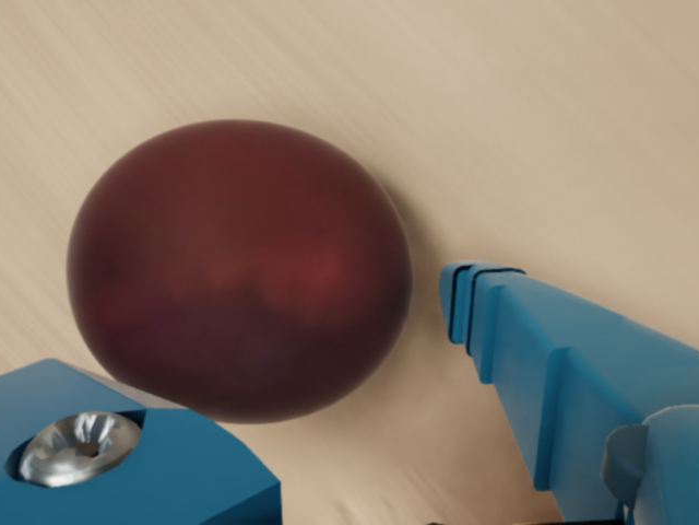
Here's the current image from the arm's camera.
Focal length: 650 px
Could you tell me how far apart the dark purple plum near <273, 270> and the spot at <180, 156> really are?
2.0 centimetres
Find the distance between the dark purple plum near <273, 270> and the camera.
8.4 centimetres
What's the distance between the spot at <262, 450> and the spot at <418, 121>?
8.6 centimetres
